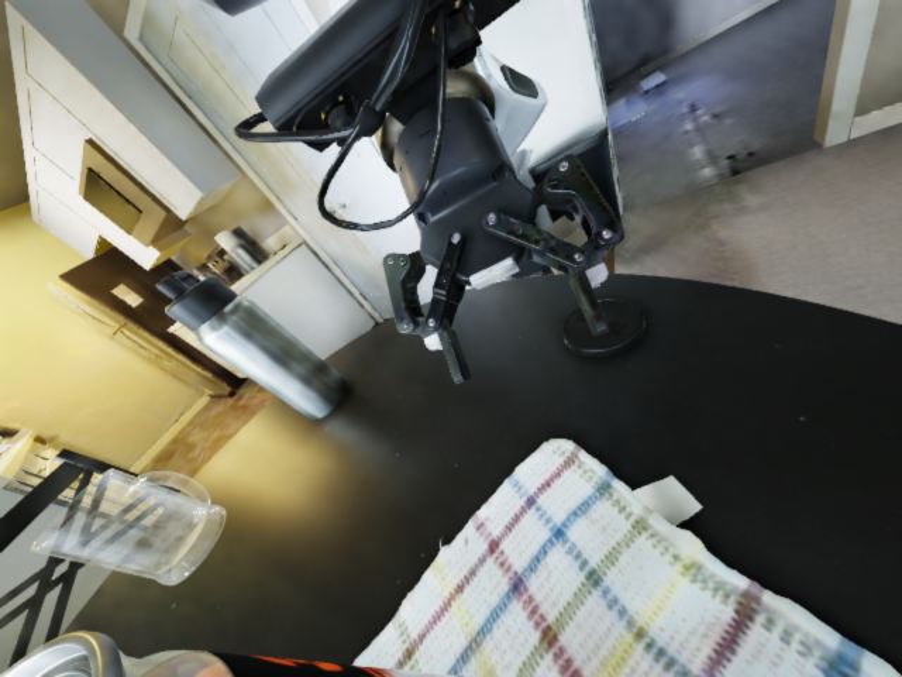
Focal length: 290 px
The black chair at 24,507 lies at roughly 0.733 m from the camera.
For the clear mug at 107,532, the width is 0.117 m.
